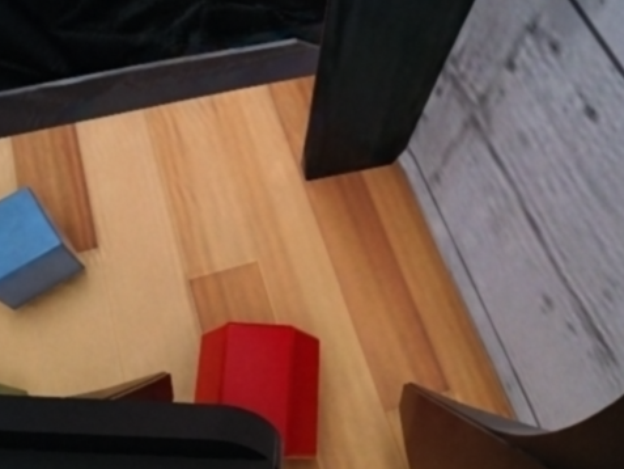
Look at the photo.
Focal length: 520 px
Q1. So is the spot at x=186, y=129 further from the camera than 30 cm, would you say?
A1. No.

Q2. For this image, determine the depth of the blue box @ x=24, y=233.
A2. Around 18.3 cm.

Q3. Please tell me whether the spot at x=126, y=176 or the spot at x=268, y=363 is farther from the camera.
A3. The spot at x=126, y=176.

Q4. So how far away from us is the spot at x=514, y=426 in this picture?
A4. Around 9.9 cm.

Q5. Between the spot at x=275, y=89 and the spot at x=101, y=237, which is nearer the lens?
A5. The spot at x=101, y=237.

